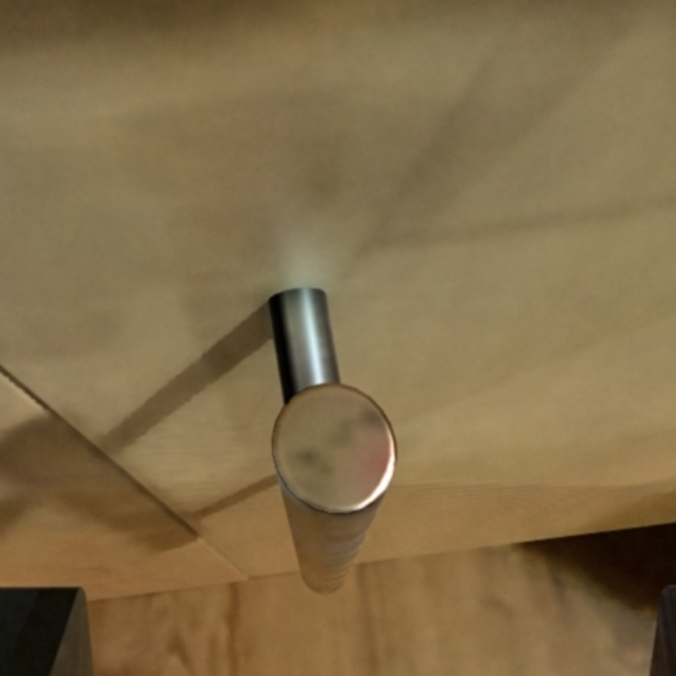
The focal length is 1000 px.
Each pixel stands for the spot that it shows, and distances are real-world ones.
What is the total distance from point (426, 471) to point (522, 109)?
0.707 ft

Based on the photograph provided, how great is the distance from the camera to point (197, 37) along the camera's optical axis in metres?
0.075

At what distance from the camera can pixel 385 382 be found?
184 mm

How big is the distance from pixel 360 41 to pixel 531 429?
18.5 cm

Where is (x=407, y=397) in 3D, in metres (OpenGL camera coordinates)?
(0.014, -0.012, -0.198)

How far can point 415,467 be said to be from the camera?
288 mm

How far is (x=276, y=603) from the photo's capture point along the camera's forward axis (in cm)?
75.3

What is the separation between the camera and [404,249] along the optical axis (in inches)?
4.77

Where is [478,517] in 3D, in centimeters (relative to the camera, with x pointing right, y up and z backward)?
(6.5, -8.3, -45.7)

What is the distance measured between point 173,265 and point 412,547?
0.492 metres

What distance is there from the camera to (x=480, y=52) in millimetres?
82

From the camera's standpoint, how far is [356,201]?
10.6 centimetres

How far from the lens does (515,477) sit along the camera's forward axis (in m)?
0.338

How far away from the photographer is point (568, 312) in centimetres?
15.6

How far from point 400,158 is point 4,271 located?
0.046 meters

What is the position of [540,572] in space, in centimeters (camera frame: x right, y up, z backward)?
(15.6, -18.1, -76.4)

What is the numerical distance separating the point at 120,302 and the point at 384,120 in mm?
49
